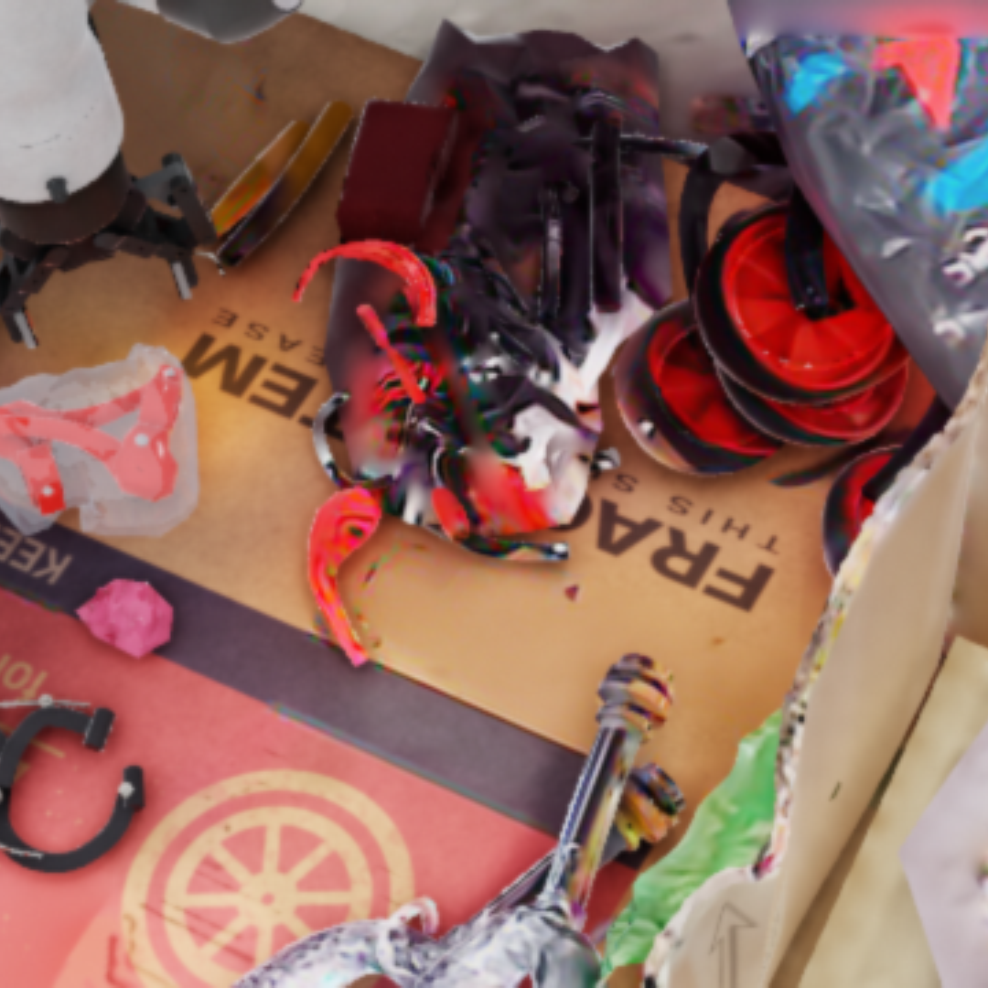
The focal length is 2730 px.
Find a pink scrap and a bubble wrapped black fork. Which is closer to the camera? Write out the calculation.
Pink scrap: pixel (119, 613), depth ≈ 168.4 cm
Bubble wrapped black fork: pixel (555, 956), depth ≈ 150.3 cm
Depths: 150.3 < 168.4
Closer to the camera: bubble wrapped black fork
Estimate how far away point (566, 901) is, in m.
1.52
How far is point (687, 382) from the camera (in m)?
1.72
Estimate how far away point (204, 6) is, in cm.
135.0
